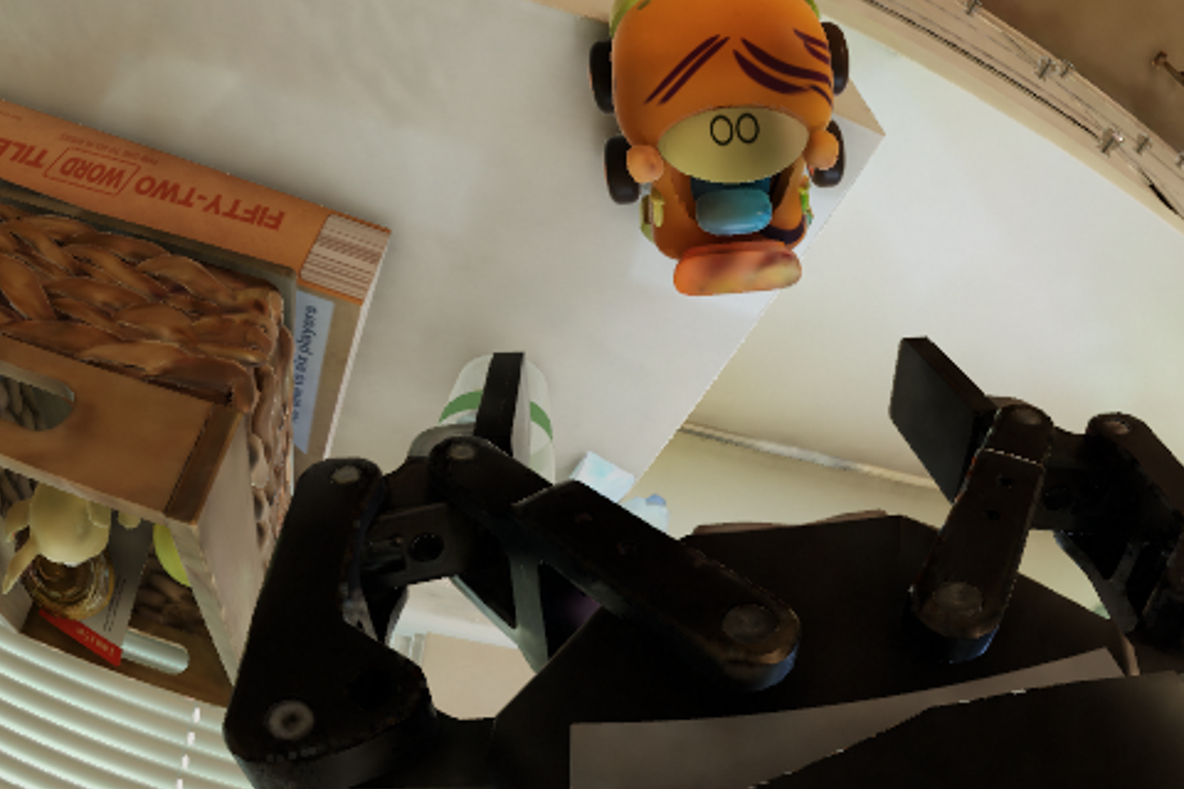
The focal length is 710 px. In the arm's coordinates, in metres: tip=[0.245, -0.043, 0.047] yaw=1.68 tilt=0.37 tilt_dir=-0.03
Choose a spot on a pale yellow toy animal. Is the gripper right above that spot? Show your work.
Pale yellow toy animal: at (60, 514)
Where the gripper would land: (677, 129)
Offset right in the picture ≈ -0.308 m
Offset up in the picture ≈ -0.144 m
Picture right, in the arm's axes = (cos(yaw), sin(yaw)) = (cos(1.68), sin(1.68)) = (-0.109, 0.994)
Picture up, in the arm's axes = (-sin(yaw), cos(yaw)) = (-0.994, -0.109)
Move = offset right × picture right + offset up × picture up = -0.308 × (-0.109, 0.994) + (-0.144) × (-0.994, -0.109) = (0.177, -0.290) m
New position = tip + move = (0.245, -0.043) + (0.177, -0.290) = (0.422, -0.333) m
Distance to move = √(0.177² + (-0.290)²) = 0.340 m
Lined up (within 0.02 m)? 0.340 ≥ 0.02, so no
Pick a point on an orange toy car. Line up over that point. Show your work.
Orange toy car: at (696, 33)
Where the gripper would land: (677, 129)
Offset right in the picture ≈ 0.004 m
Offset up in the picture ≈ 0.044 m
Picture right, in the arm's axes = (cos(yaw), sin(yaw)) = (cos(1.68), sin(1.68)) = (-0.109, 0.994)
Picture up, in the arm's axes = (-sin(yaw), cos(yaw)) = (-0.994, -0.109)
Move = offset right × picture right + offset up × picture up = 0.004 × (-0.109, 0.994) + 0.044 × (-0.994, -0.109) = (-0.044, -0.001) m
New position = tip + move = (0.245, -0.043) + (-0.044, -0.001) = (0.201, -0.044) m
Distance to move = √((-0.044)² + (-0.001)²) = 0.044 m
Lined up already (within 0.02 m)? 0.044 ≥ 0.02, so no
